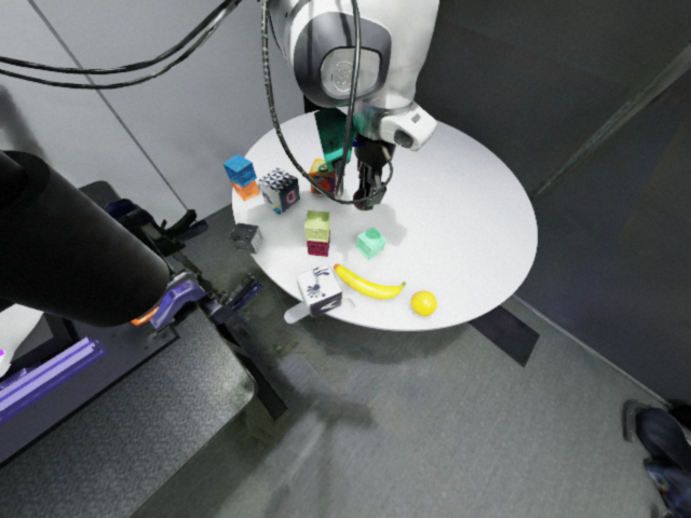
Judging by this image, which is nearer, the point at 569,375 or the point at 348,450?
the point at 348,450

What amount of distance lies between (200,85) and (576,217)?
69.63 inches

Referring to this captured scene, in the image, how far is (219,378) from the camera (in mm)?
333

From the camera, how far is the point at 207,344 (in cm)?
35.5

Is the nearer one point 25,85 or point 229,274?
point 25,85

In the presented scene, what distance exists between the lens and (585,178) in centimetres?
85.5

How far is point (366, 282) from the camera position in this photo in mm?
545

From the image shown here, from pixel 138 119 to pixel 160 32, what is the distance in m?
0.34

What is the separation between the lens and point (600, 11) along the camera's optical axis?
65.1cm

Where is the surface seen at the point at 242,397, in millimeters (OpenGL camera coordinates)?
(-146, -196, -322)

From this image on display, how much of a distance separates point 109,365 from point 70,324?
0.330ft

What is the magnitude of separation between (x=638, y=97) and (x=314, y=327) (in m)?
1.48

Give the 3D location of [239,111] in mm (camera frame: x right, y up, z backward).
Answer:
(-594, 823, -1275)

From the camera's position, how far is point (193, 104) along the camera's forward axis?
1.10 meters

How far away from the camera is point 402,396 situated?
110.6 cm

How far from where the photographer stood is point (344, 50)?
0.24m

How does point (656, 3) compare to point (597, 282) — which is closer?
point (656, 3)
